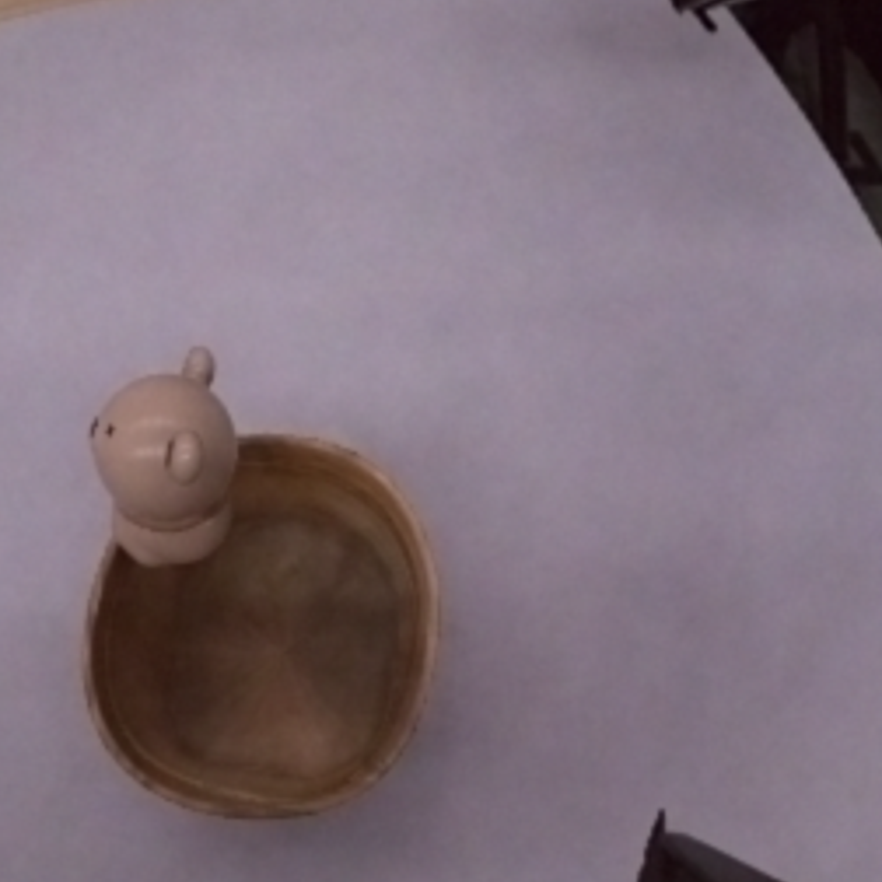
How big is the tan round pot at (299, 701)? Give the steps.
Real size ≈ 6.6 cm
Edges: (95, 577), (440, 593)
Size in pixels = √((440 - 95)² + (593 - 577)²) = 345 px
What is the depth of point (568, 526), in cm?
22.7
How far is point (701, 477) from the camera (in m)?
0.234
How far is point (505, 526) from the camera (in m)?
0.227
